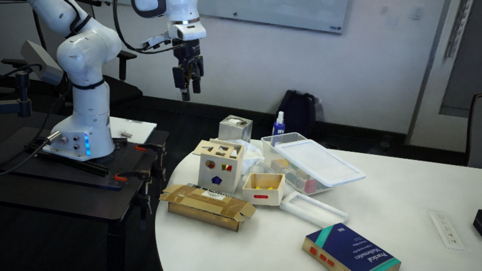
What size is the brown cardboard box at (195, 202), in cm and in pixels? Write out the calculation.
True size ≈ 28.5 cm
Edge pixels: (165, 193), (246, 218)
Size in the image = √((246 - 165)² + (218 - 193)²) = 85 px
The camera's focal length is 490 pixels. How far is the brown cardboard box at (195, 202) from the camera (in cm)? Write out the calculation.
Depth = focal length · true size / size in the image = 490 · 28.5 / 85 = 164.3 cm
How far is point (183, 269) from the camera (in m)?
1.41
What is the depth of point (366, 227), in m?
1.73
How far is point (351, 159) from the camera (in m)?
2.23
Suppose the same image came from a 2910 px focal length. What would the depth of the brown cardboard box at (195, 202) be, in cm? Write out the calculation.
Depth = focal length · true size / size in the image = 2910 · 28.5 / 85 = 975.7 cm
